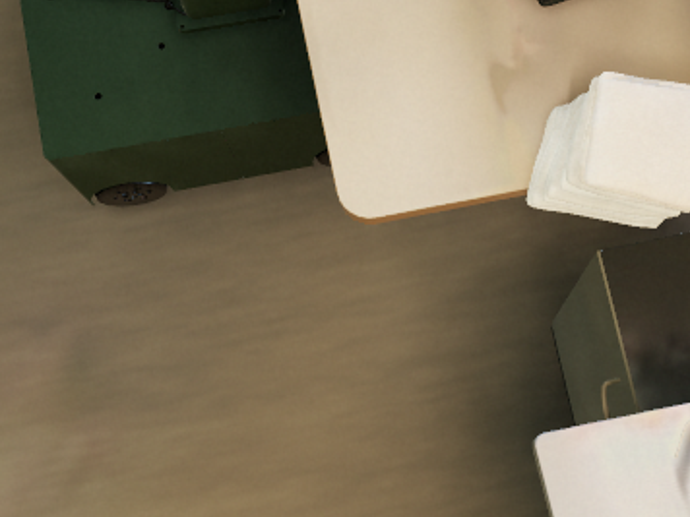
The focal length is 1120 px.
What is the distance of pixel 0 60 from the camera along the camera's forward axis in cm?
232.0

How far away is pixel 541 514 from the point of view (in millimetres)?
2038

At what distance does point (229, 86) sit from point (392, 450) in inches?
28.23

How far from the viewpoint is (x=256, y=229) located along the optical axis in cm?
220.6

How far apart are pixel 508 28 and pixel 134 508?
1.140 meters

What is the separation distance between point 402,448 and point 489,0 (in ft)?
3.023

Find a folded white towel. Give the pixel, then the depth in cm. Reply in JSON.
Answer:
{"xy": [632, 132], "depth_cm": 133.5}

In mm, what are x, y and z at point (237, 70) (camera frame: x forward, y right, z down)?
(1952, -174, -316)

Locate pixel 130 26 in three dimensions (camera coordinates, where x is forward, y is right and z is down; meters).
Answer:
(1.982, -0.351, -0.390)

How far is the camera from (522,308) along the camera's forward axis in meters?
2.134

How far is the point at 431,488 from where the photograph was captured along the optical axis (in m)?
2.064

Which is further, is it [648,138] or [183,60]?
[183,60]

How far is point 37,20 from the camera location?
1.994 m

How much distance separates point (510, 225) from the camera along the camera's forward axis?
2.176 meters

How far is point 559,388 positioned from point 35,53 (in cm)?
108.9

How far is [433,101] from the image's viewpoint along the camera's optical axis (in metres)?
1.460
